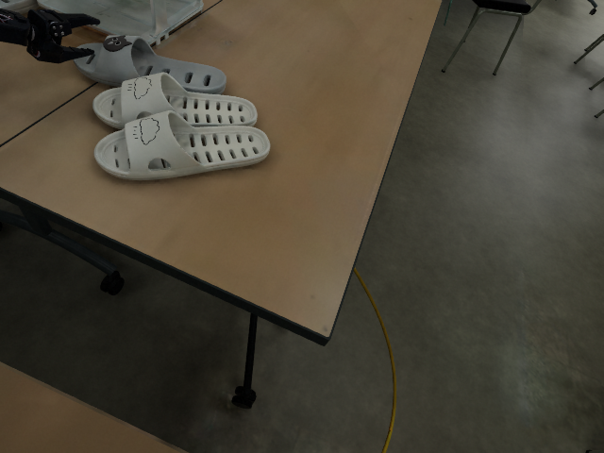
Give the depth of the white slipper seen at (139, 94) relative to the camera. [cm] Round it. 58
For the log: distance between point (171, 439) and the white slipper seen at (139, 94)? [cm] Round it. 87
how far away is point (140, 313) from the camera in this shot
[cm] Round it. 114
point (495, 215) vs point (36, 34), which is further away point (495, 215)
